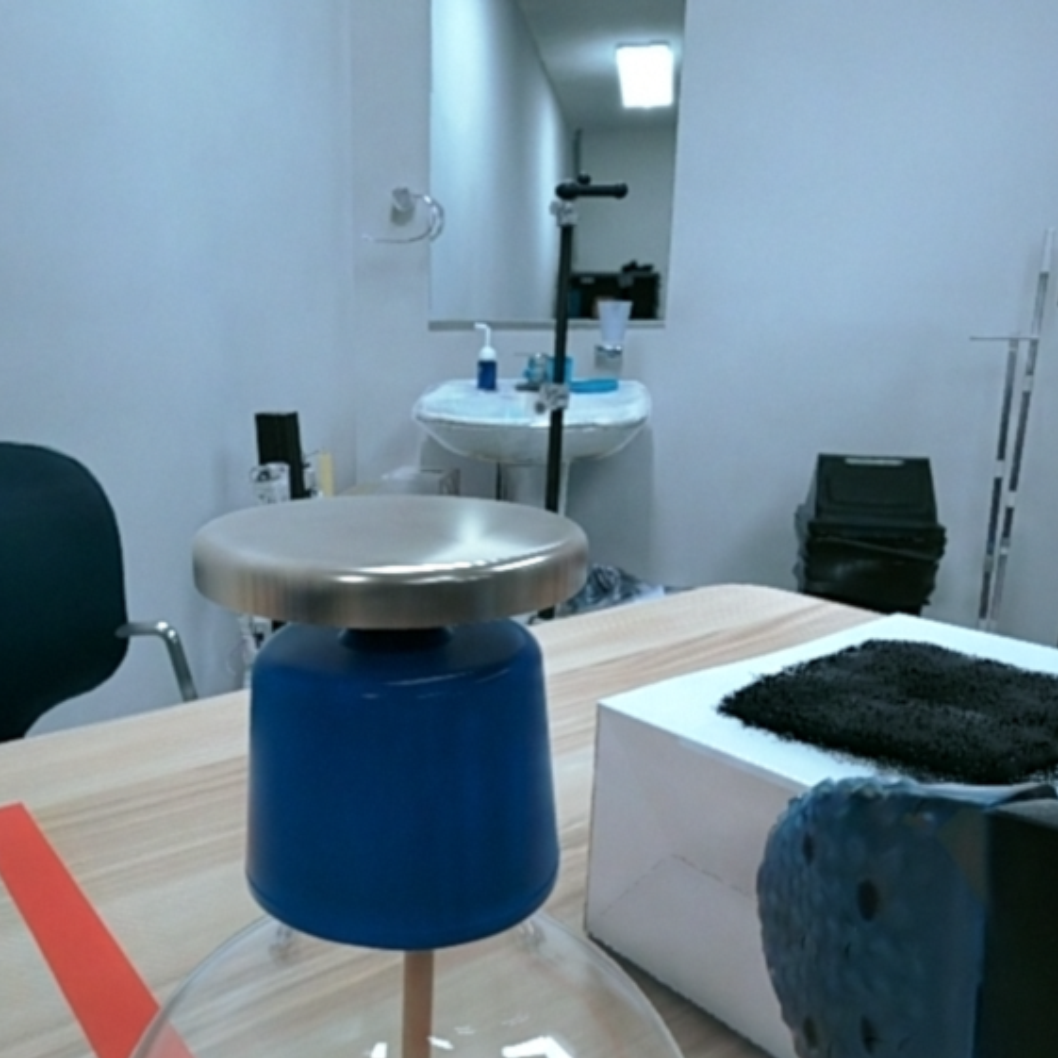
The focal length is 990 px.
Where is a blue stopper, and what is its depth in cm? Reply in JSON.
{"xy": [368, 708], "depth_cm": 10.7}
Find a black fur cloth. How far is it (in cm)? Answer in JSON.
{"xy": [979, 700], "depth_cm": 27.2}
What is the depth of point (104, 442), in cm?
154.4
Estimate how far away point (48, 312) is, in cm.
138.5
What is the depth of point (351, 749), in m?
0.109
